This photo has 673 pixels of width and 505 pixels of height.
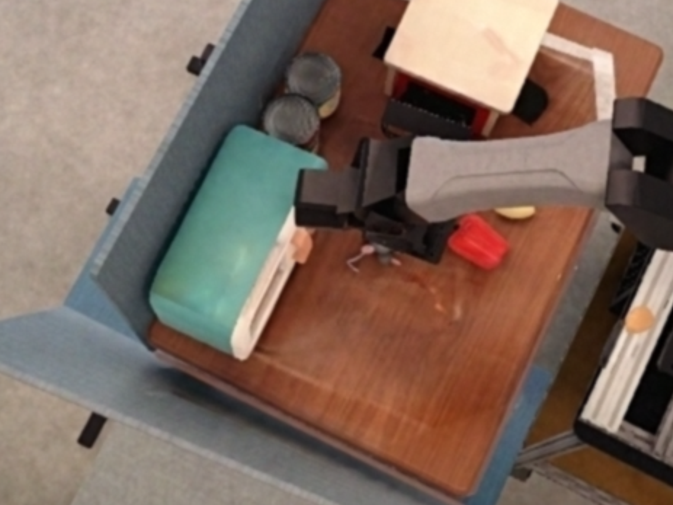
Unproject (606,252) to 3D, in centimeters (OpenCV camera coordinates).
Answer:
(48.6, 0.0, 196.1)

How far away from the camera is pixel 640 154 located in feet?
2.934

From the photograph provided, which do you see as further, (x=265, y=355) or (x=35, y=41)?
(x=35, y=41)

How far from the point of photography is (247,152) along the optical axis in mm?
1119

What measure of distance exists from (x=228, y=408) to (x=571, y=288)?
2.873 ft

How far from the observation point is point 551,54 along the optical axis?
132.3cm

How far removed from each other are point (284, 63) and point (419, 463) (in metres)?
0.490

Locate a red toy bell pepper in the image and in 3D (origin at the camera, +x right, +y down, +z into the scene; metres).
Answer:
(486, 253), at (0.168, 0.002, 1.217)

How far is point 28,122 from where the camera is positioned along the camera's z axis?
1.987 m

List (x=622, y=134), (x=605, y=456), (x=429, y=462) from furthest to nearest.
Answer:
(x=605, y=456)
(x=429, y=462)
(x=622, y=134)

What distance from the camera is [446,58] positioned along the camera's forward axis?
3.955ft

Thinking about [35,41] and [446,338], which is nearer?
[446,338]

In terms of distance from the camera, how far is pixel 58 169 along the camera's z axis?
1.966 meters

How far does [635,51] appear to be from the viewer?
132.8cm

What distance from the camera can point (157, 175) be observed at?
38.61 inches

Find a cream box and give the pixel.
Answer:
(484, 31)

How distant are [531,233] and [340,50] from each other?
0.318m

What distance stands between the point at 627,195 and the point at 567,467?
3.133 ft

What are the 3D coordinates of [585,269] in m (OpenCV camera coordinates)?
(0.445, 0.032, 1.951)
